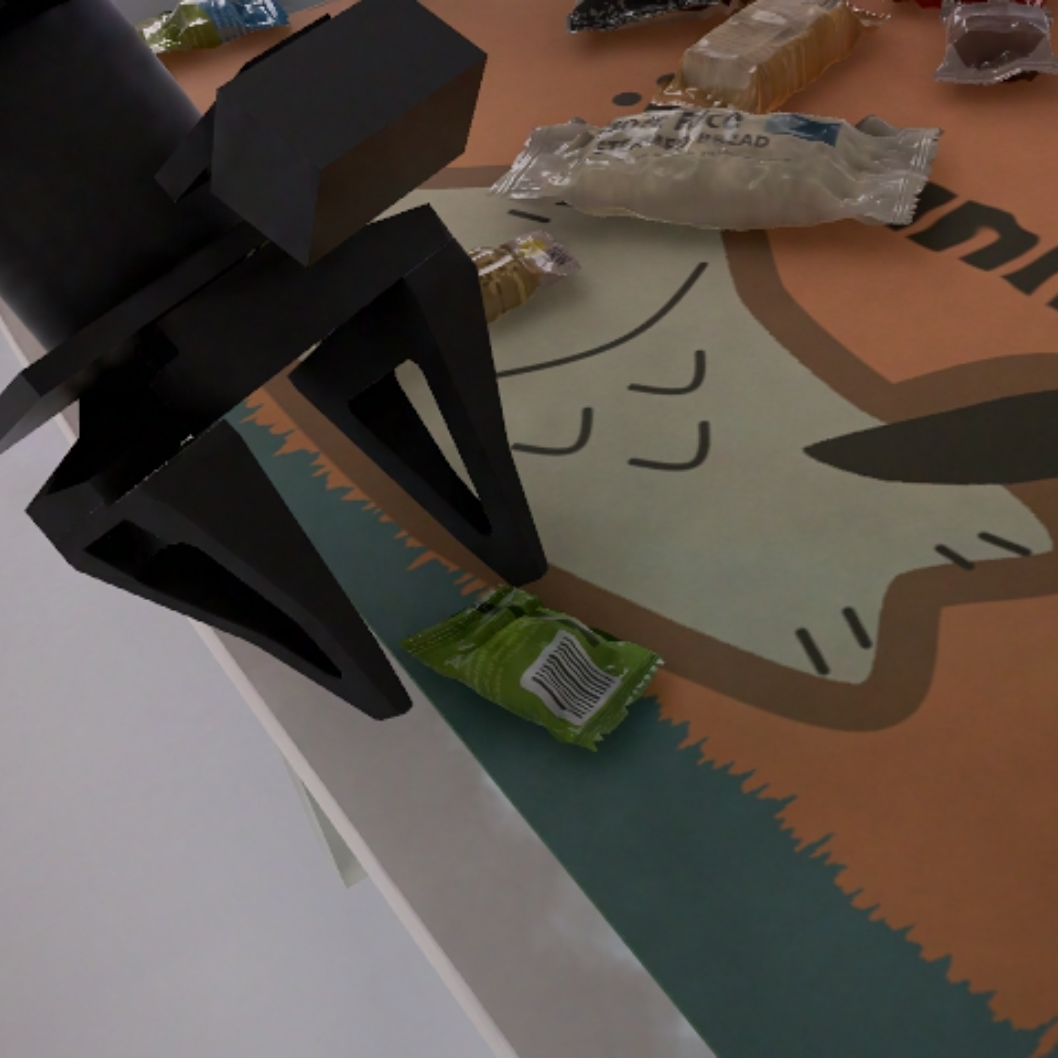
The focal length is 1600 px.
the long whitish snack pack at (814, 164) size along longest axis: 5 in
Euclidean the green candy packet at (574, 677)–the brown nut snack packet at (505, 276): 6 in
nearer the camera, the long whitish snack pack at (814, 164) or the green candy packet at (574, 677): the green candy packet
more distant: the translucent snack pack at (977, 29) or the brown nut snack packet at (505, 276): the translucent snack pack
